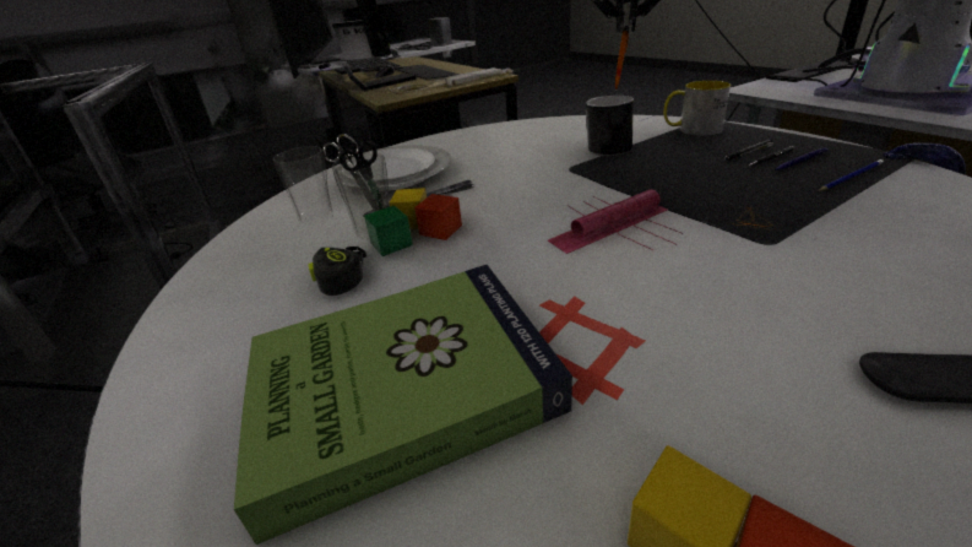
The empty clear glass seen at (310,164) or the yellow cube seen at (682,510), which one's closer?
The yellow cube

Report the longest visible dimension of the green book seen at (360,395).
Roughly 25.4 cm

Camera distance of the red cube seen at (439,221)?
Roughly 63.3 cm

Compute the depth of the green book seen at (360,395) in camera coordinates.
Roughly 35.4 cm

